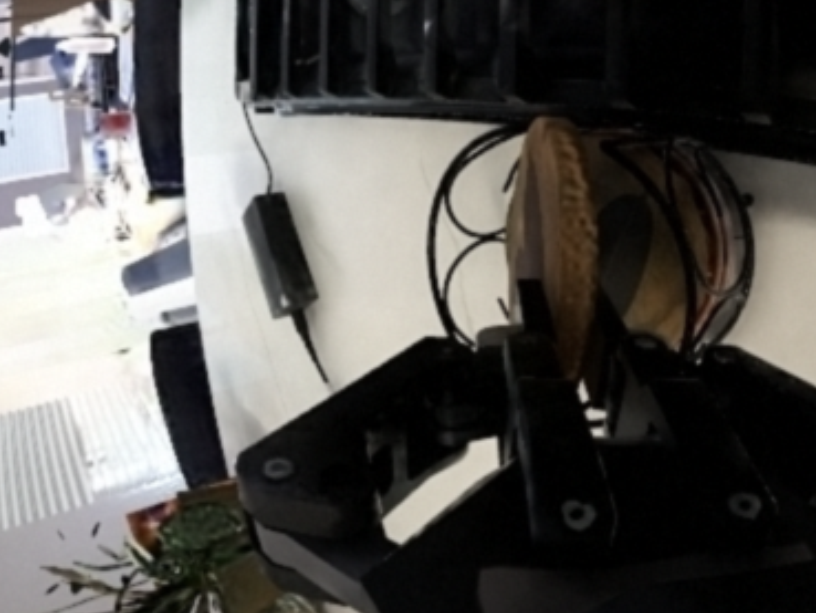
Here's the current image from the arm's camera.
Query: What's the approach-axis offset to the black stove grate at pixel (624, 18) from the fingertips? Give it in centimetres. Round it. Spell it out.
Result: Eight centimetres
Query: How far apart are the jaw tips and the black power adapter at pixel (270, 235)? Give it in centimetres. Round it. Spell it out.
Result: Thirty-nine centimetres
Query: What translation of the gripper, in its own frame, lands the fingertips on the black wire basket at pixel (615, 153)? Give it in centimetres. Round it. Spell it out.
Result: Right: two centimetres, up: five centimetres and forward: one centimetre
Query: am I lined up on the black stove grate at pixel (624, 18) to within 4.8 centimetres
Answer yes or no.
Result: No
